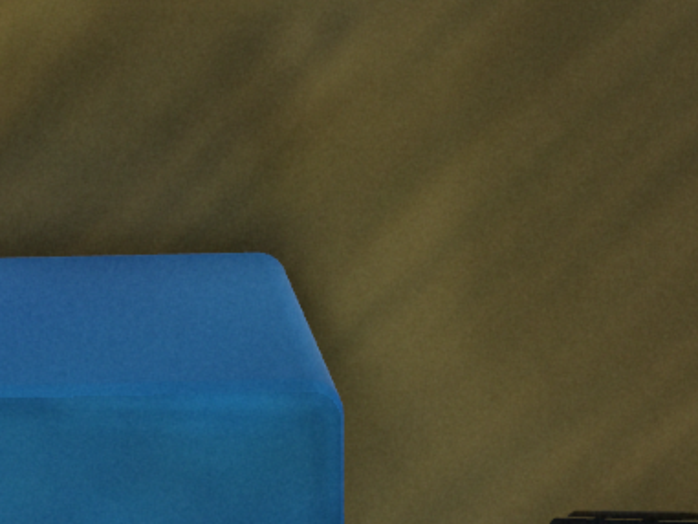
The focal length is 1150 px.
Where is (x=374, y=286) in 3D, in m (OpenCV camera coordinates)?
(0.002, 0.002, 0.103)

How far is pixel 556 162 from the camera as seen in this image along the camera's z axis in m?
0.10

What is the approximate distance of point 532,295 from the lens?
0.11m

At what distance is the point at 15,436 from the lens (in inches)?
2.70

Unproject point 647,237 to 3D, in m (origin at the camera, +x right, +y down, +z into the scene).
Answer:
(0.025, -0.002, 0.107)

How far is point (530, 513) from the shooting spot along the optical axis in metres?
0.11

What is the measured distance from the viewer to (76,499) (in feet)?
0.23

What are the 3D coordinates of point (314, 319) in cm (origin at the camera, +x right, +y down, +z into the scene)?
(-0.3, 0.5, 10.3)

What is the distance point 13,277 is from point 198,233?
0.02 meters

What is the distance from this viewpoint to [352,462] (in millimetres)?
108

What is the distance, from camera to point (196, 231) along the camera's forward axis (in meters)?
0.10

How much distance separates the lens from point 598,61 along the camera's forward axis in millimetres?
101

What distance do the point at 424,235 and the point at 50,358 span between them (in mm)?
40

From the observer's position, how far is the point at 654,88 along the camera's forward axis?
0.337 feet
